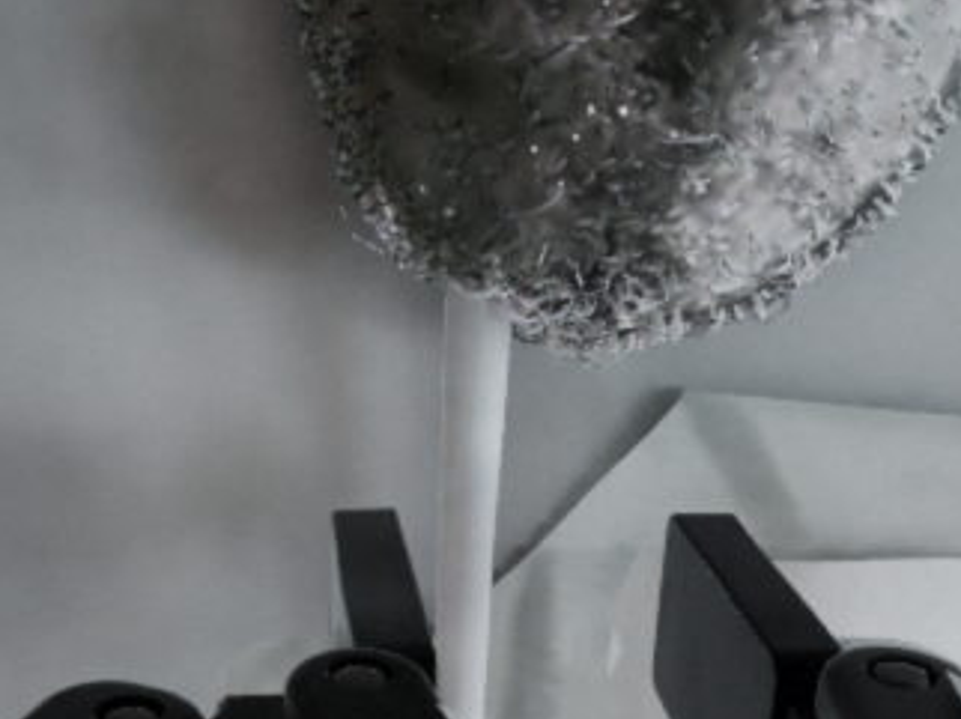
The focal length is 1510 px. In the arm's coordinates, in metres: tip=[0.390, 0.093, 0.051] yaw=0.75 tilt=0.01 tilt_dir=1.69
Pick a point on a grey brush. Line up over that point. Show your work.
Grey brush: pixel (708, 198)
Going straight down, the gripper lands at: (490, 506)
Error right in the image ≈ 0.018 m
Error up in the image ≈ 0.042 m
Image right, in the arm's axes = (cos(yaw), sin(yaw)) = (cos(0.75), sin(0.75)) = (0.732, 0.682)
Image up, in the arm's axes = (-sin(yaw), cos(yaw)) = (-0.682, 0.732)
Move = error right × image right + error up × image up = 0.018 × (0.732, 0.682) + 0.042 × (-0.682, 0.732) = (-0.015, 0.043) m
Target = tip + move = (0.390, 0.093) + (-0.015, 0.043) = (0.375, 0.136) m
Distance to move = √((-0.015)² + 0.043²) = 0.046 m
Lined up to begin with (within 0.02 m)? 0.046 ≥ 0.02, so no
